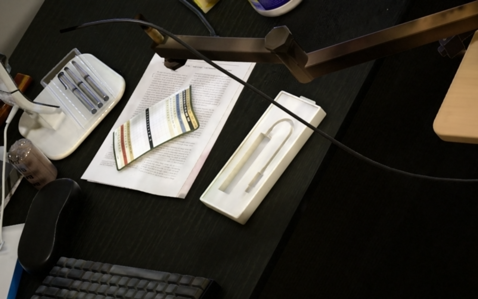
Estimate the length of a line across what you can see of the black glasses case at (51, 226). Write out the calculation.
Physical size ≈ 7.6 cm
Endpoints: (26, 219), (71, 233)
Size in the image = √((71 − 26)² + (233 − 219)²) = 47 px
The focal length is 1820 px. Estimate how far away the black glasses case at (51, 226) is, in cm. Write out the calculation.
Depth = focal length × physical size / size in the image = 1820 × 7.6 / 47 = 294.3 cm
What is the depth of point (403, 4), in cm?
270.5
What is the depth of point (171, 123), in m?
2.82
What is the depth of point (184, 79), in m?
2.88
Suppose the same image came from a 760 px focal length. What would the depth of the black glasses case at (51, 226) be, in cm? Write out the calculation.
Depth = focal length × physical size / size in the image = 760 × 7.6 / 47 = 122.9 cm
